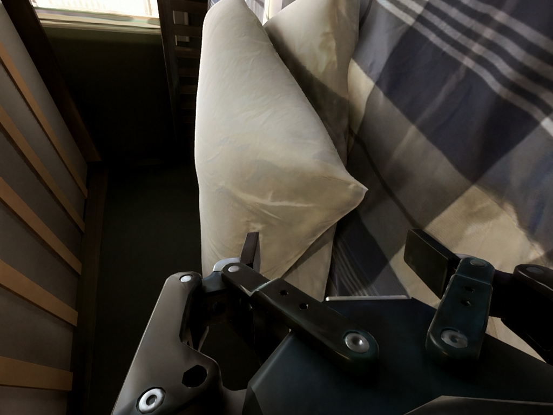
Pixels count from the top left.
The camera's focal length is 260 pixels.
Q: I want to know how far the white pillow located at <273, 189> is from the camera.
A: 31.6 centimeters
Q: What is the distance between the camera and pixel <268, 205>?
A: 34.2 centimeters
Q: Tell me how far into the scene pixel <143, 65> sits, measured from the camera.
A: 138.3 centimeters
